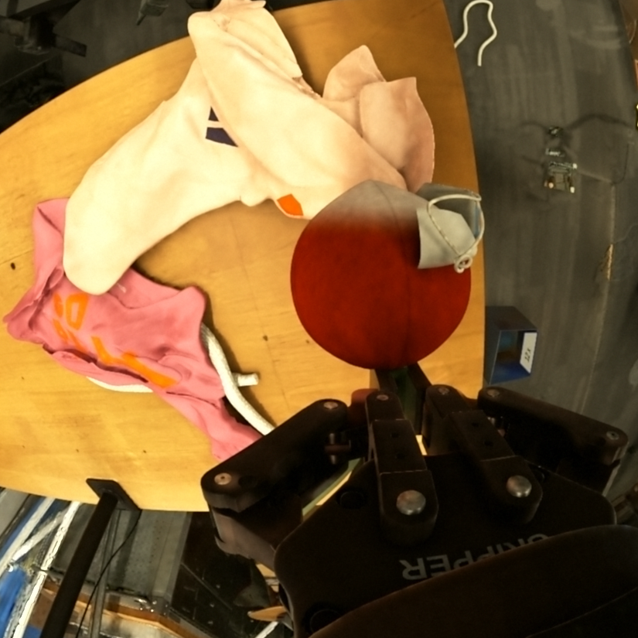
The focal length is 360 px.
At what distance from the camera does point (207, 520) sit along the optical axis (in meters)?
1.311

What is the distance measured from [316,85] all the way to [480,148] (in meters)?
1.053

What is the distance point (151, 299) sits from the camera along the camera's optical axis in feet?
1.040

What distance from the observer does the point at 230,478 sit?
8.4 centimetres

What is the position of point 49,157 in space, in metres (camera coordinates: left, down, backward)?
(0.274, -0.157, -0.264)

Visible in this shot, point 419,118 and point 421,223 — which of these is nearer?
point 421,223

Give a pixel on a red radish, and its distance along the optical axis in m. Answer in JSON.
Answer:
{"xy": [396, 289], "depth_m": 0.115}

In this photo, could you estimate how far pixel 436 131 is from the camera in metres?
0.266

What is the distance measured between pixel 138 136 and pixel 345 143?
16.4 cm

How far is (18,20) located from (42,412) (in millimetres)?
526

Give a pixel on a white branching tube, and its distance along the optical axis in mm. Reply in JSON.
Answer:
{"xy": [240, 404], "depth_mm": 362}

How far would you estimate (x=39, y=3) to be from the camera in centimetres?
17.1

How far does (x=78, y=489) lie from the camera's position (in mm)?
509

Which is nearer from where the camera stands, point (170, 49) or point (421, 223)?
point (421, 223)

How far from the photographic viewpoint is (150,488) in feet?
1.586

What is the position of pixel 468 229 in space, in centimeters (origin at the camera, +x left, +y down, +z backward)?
(-5.2, -3.1, -11.5)

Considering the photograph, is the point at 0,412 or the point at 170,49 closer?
the point at 170,49

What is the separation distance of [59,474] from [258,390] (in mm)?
469

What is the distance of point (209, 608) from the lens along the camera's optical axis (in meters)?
1.094
